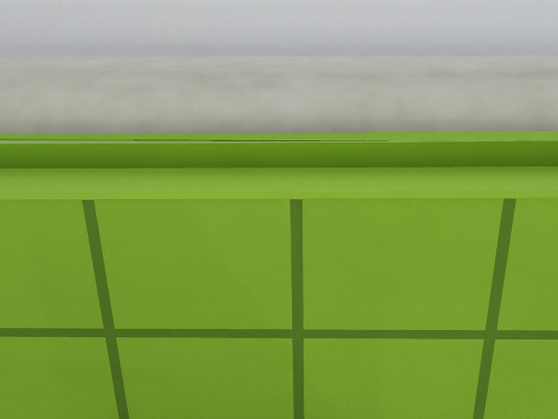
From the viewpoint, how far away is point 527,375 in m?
0.063

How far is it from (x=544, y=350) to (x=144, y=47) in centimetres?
7.1

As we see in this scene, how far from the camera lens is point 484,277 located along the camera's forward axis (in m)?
0.058

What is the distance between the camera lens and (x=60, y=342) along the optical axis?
0.063m

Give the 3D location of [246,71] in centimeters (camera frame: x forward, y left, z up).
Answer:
(7.7, 0.3, 1.5)

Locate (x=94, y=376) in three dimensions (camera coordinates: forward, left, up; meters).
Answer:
(0.065, 0.017, -0.015)

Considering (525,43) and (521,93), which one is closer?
(521,93)

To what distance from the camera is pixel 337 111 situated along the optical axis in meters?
0.069

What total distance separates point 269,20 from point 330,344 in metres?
0.057

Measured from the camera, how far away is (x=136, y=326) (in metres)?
0.062

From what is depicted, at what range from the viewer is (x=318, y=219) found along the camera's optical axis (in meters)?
0.056

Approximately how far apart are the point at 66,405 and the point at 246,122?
3.1 centimetres

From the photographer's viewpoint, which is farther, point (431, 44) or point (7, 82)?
point (431, 44)

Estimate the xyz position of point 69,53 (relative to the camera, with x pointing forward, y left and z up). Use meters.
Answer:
(0.107, 0.031, 0.023)

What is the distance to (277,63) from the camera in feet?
0.264

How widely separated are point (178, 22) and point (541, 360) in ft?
0.226

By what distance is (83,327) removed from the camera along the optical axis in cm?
6.2

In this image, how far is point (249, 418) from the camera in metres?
0.066

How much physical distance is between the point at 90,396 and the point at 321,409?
0.021 m

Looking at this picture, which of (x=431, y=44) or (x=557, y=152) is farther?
(x=431, y=44)

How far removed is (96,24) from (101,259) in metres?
0.056
